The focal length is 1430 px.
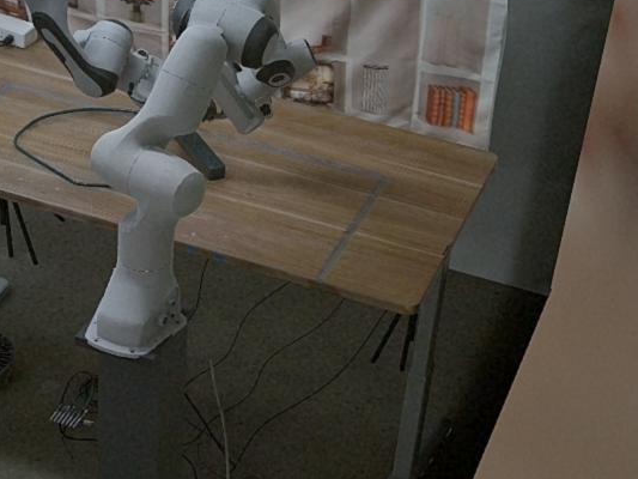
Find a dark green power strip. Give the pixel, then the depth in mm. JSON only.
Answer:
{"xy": [210, 168], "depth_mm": 3418}

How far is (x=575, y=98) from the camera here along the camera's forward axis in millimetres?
4316

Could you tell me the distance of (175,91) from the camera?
2704mm

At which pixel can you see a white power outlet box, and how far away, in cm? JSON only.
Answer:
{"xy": [6, 30], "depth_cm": 390.4}

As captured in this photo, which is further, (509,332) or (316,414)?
(509,332)

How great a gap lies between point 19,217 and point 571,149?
5.647 ft

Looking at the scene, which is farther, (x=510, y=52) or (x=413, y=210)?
(x=510, y=52)

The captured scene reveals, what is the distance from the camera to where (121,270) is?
2.852m

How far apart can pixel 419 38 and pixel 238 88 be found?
57.2 cm

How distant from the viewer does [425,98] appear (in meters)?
3.686

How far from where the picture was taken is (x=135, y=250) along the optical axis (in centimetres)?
280.6

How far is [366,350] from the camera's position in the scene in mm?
4366

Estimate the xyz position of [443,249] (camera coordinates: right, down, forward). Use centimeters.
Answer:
(28.4, 2.3, 327.5)

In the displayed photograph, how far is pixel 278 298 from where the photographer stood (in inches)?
179.05

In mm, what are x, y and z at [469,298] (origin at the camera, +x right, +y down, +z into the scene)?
(488, 192, 4642)

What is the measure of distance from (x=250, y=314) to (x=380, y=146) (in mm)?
1013

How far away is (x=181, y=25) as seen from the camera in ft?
9.143

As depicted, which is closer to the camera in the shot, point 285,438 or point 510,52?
point 285,438

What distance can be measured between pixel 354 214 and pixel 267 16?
690 millimetres
